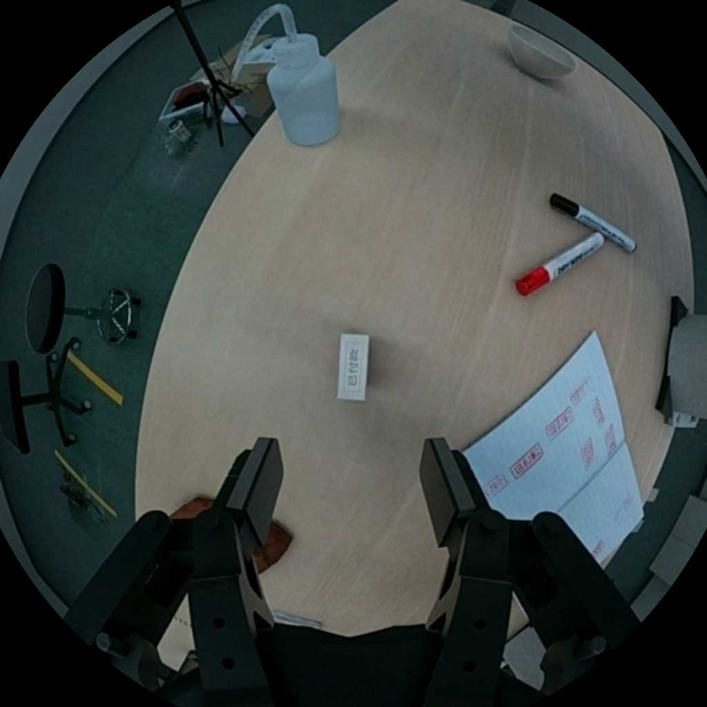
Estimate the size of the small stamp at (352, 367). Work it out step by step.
True span ≈ 3.4 cm
Endpoints: (351, 399), (355, 334)
Span in the image = √((355 - 351)² + (399 - 334)²) = 65 px
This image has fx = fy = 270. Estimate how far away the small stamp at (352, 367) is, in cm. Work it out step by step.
Depth = focal length × true span / span in the image = 270 × 3.4 / 65 = 14.1 cm
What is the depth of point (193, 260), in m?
0.206
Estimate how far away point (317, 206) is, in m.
0.203
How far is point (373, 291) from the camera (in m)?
0.204
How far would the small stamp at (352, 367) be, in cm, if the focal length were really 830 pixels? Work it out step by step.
Depth = focal length × true span / span in the image = 830 × 3.4 / 65 = 43.4 cm
